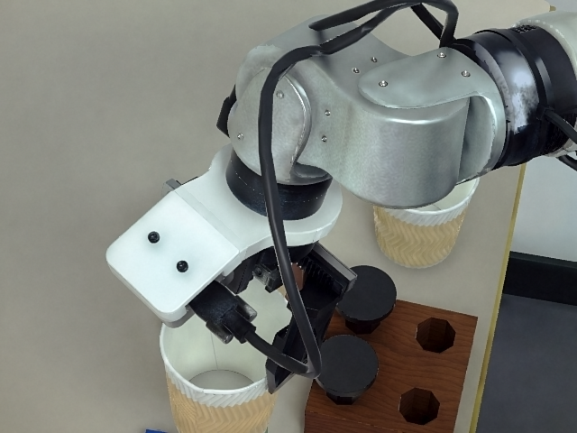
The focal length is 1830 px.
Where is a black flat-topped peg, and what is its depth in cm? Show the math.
Location: (359, 365)
Endpoints: (343, 404), (351, 335)
Apparent span = √((351 - 343)² + (404 - 335)²) = 69 px
Actual span ≈ 4.5 cm
Depth = focal length × actual span / apparent span = 1830 × 4.5 / 69 = 119.3 cm
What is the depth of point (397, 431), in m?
1.125
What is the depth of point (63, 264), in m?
1.232
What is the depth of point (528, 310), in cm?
211.1
